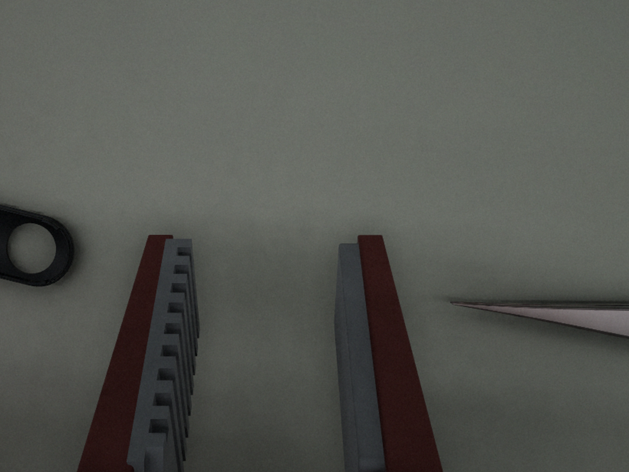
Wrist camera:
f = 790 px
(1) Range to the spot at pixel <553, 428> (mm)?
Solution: 161 millimeters.
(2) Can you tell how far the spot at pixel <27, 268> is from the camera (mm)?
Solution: 157 millimeters.
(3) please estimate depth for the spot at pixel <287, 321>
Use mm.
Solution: 159 millimeters.
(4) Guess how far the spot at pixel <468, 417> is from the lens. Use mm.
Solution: 161 millimeters.
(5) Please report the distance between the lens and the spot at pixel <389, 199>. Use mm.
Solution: 157 millimeters.
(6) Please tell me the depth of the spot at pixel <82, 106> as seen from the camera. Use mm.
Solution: 155 millimeters.
